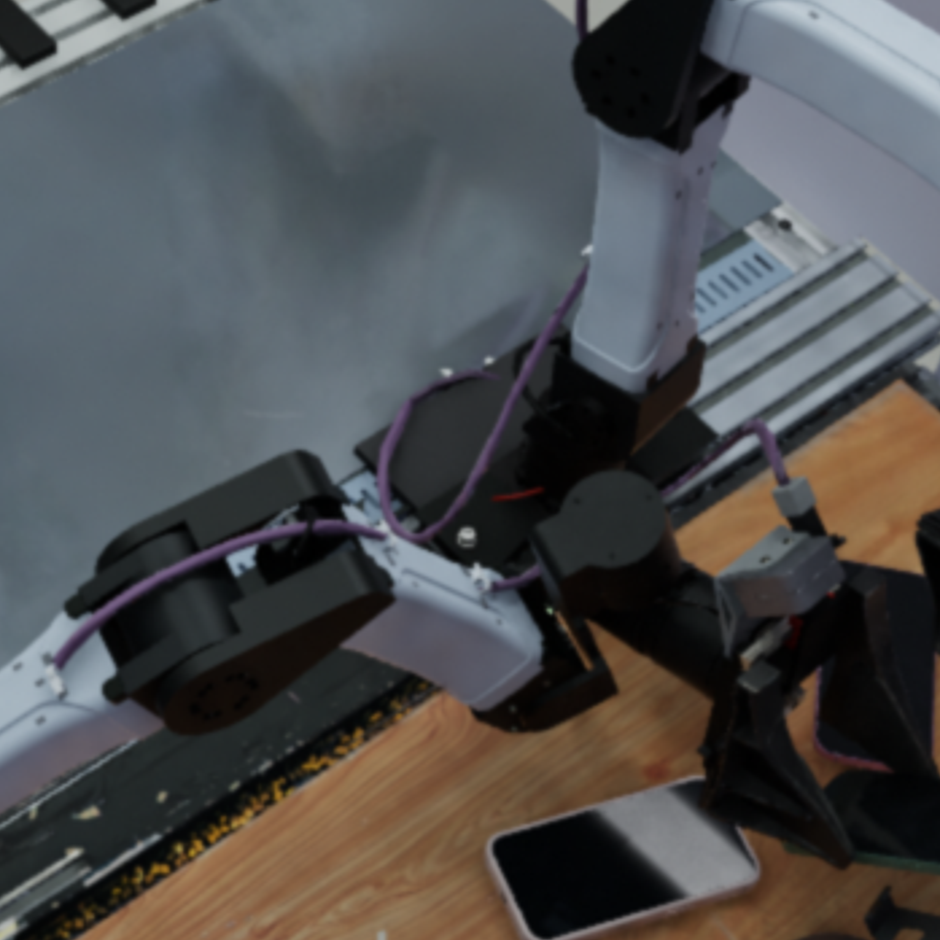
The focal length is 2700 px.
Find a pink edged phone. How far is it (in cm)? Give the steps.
Location: (585, 855)
Edge pixels: (603, 802), (641, 925)
Size in the image = √((641 − 603)² + (925 − 802)²) = 129 px
True size ≈ 7.7 cm
Distance from the camera = focal length × true size / size in the image = 2700 × 7.7 / 129 = 161.2 cm
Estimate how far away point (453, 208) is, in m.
1.86
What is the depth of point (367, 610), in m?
1.29
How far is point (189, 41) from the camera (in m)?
1.95
